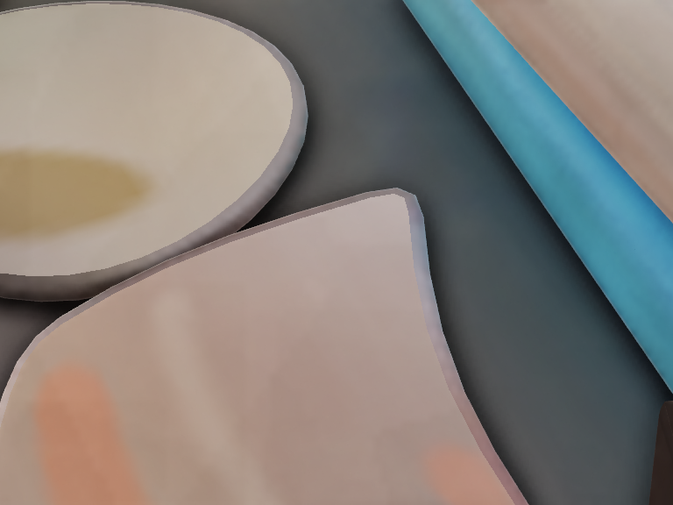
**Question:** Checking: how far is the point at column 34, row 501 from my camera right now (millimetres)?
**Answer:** The camera is 112 mm from the point at column 34, row 501.

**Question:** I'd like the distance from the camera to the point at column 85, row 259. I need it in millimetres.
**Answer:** Around 132 mm.

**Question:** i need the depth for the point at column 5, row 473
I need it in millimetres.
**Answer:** Looks like 114 mm.

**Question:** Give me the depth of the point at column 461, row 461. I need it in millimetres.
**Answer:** 114 mm, roughly.

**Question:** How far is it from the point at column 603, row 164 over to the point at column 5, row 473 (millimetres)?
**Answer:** Around 75 mm.

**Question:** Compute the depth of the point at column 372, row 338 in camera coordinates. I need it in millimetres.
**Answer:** I'd estimate 124 mm.

